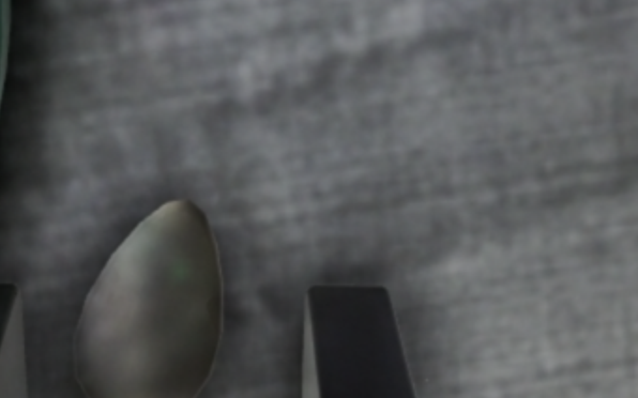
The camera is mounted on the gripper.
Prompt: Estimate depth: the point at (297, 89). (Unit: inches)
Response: 5.1 inches

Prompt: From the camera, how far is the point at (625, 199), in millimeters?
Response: 134 millimeters

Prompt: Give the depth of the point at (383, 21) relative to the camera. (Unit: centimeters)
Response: 12.7 centimeters

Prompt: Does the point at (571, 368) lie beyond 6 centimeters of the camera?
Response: Yes

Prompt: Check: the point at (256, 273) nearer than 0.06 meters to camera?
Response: No

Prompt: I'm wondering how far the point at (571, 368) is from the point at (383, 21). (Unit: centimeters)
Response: 3.7 centimeters

